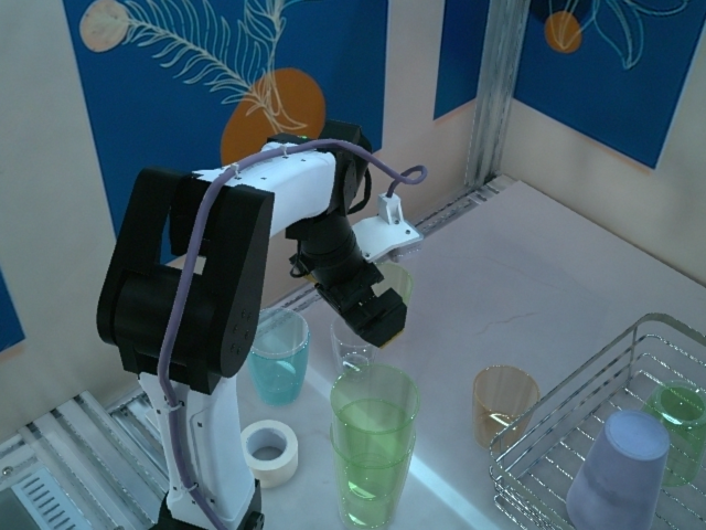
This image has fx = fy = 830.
Of the metal wire dish rack at pixel (x=693, y=334) and the purple cup at pixel (x=600, y=481), the camera is closer to the purple cup.
The z-distance from the camera to the tall green cup at pixel (x=364, y=420) is 33.0 inches.
The camera's distance to the spot at pixel (x=469, y=95) comes out to 49.8 inches.
Seen from the camera, the teal cup at pixel (x=285, y=381) lies at a depth of 37.2 inches.
The image puts the spot at pixel (x=574, y=194) at a depth of 50.5 inches.
The distance between the lens and the spot at pixel (x=65, y=284) is 35.0 inches.
